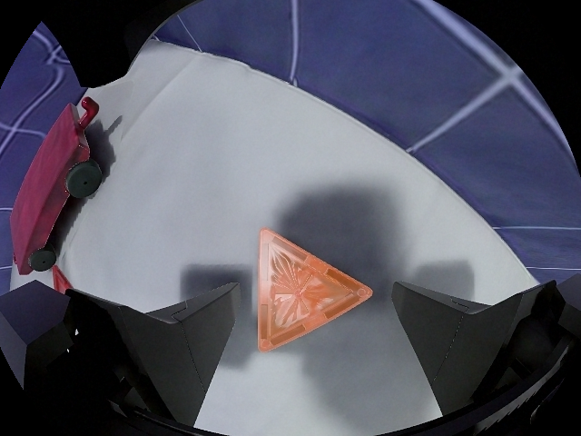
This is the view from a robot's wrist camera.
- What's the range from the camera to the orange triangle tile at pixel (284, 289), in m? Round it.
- I'd say 0.11 metres.
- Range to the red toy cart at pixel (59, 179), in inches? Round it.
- Roughly 4 inches.
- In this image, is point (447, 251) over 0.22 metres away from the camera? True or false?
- False.
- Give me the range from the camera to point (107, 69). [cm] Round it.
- Approximately 1 centimetre.
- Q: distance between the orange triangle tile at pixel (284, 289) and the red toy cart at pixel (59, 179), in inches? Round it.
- Close to 7 inches.
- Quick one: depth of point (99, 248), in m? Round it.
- That's 0.12 metres.
